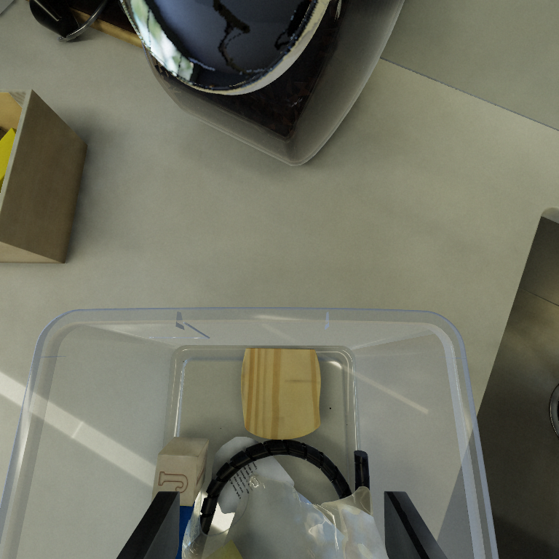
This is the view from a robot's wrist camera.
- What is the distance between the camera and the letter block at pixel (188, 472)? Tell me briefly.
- About 17.7 cm from the camera.
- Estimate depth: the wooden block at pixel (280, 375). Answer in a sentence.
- The wooden block at pixel (280, 375) sits about 21.2 cm away.
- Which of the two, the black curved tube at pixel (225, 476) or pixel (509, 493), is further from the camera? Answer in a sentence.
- Pixel (509, 493) is farther.
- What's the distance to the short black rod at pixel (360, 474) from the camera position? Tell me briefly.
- Estimated at 19.0 cm.
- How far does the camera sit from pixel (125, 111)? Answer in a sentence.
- The depth is 28.2 cm.
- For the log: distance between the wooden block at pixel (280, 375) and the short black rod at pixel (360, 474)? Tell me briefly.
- About 9.0 cm, straight-line.
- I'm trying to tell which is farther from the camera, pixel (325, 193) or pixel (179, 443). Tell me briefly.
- Pixel (325, 193).
